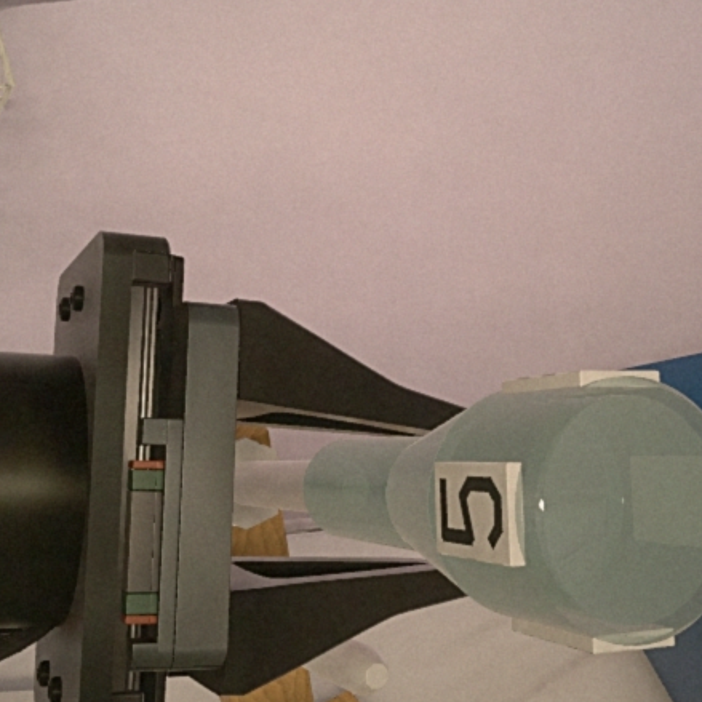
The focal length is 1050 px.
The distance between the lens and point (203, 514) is 20.1 cm.
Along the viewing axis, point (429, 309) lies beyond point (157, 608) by 43.8 cm.
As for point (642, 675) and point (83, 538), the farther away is point (642, 675).
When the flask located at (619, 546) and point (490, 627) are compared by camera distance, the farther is point (490, 627).
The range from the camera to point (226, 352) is 20.5 cm.
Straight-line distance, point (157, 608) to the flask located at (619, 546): 8.5 cm.
